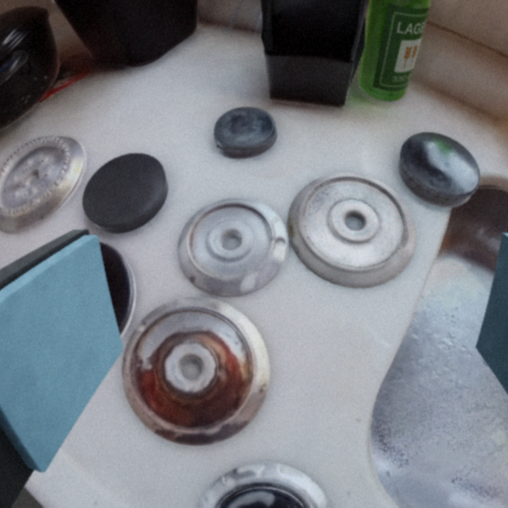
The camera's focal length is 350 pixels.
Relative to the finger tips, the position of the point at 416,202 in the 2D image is higher.
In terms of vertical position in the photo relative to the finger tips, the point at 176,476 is further down.
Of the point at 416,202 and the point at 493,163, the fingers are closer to the point at 416,202.
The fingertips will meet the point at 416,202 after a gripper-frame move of 11.2 cm right, 2.8 cm down and 23.7 cm forward.
